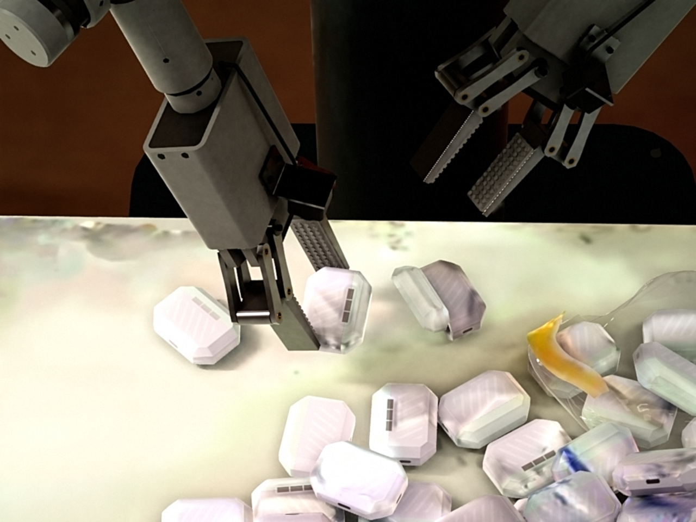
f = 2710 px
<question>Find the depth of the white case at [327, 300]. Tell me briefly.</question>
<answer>It's about 1.80 meters away.</answer>
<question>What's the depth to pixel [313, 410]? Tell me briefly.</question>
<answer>Depth: 1.78 meters.</answer>
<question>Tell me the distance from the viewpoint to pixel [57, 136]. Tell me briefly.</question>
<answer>2.91 meters from the camera.</answer>
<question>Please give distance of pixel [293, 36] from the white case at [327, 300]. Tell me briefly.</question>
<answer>~1.22 meters</answer>
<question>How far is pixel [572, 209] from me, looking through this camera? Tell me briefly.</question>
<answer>2.52 meters or so.</answer>
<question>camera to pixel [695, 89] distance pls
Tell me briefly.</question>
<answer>That's 2.93 meters.</answer>
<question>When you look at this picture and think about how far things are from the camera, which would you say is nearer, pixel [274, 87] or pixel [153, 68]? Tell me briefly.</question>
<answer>Pixel [153, 68] is closer to the camera.</answer>
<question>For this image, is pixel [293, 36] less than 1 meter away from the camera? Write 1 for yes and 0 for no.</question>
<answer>0</answer>
